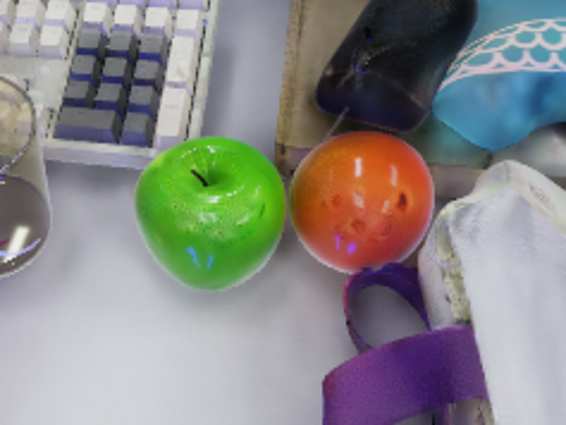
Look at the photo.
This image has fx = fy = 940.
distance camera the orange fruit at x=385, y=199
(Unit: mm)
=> 470 millimetres
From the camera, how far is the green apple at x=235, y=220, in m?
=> 0.467 metres
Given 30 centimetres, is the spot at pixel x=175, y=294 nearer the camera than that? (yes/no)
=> No
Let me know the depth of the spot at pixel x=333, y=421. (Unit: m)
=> 0.420 metres
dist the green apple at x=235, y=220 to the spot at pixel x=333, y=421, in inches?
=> 4.3 inches
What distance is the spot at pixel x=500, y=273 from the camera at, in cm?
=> 43.1 centimetres
